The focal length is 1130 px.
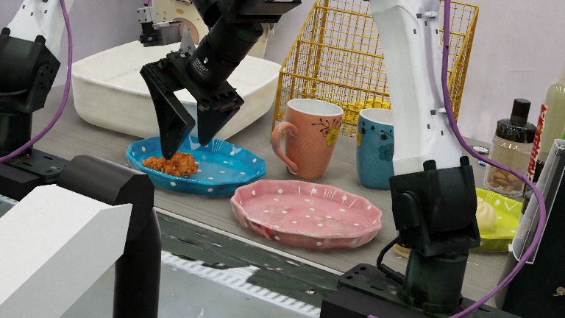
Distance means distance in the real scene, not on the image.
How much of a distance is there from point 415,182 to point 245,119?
0.630 m

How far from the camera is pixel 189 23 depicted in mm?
1997

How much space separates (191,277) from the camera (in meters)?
1.263

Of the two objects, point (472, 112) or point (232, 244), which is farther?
point (472, 112)

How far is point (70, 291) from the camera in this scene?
0.586 metres

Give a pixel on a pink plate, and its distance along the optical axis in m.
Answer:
(355, 218), 1.487 m

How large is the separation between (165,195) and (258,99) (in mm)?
366

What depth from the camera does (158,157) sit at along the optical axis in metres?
1.617

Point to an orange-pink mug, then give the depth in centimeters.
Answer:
(310, 147), 160.5 centimeters

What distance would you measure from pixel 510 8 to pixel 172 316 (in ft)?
3.315

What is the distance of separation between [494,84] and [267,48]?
46.2 centimetres

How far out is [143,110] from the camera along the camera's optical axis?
1.673 meters

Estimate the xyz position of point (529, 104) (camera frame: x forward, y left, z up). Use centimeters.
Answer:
(167.0, -36.6, 8.1)

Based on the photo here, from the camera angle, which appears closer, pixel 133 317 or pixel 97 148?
pixel 133 317

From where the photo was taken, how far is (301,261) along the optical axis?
1.359 m

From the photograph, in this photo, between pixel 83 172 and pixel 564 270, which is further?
pixel 564 270

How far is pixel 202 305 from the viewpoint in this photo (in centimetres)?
119.9

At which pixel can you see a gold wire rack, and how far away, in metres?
(278, 98), 1.748 metres

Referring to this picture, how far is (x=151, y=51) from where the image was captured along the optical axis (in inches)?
78.49

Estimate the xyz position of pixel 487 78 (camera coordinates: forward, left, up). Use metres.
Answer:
(1.979, -0.360, 0.142)
